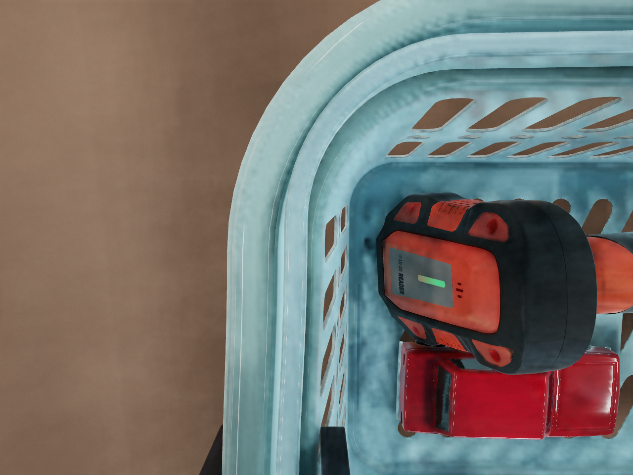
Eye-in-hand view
(1) Quick one: depth of the spot at (x=96, y=447)?
A. 0.042 m
B. 0.085 m
C. 0.173 m
D. 0.351 m
Solution: D
(2) hey which is further back, the spot at (x=174, y=278) or the spot at (x=487, y=182)
A. the spot at (x=174, y=278)
B. the spot at (x=487, y=182)
Solution: A
(3) What's the camera's distance to the spot at (x=140, y=245)?
A. 0.606 m
B. 1.086 m
C. 0.338 m
D. 0.189 m
Solution: C
(4) The spot at (x=10, y=260) — depth?
A. 0.166 m
B. 0.687 m
C. 0.338 m
D. 1.400 m
Solution: C
(5) Depth of the spot at (x=464, y=472) from the viewer?
A. 0.619 m
B. 0.305 m
C. 0.150 m
D. 0.074 m
Solution: B
(6) i need the depth for the spot at (x=0, y=449)
A. 0.219 m
B. 0.350 m
Solution: B
(7) How distant is the spot at (x=174, y=278) from the spot at (x=96, y=447)?
A. 0.060 m
B. 0.119 m
C. 0.234 m
D. 0.031 m
Solution: B
